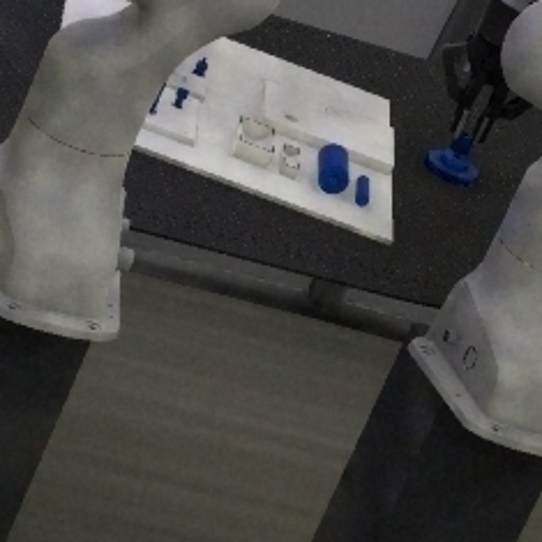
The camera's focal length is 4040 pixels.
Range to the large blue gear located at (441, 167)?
14.4 ft.
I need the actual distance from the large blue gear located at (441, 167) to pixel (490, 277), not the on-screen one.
1.6 ft.
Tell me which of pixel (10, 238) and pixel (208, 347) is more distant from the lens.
Pixel (208, 347).
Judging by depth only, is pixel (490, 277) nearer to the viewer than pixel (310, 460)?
Yes.
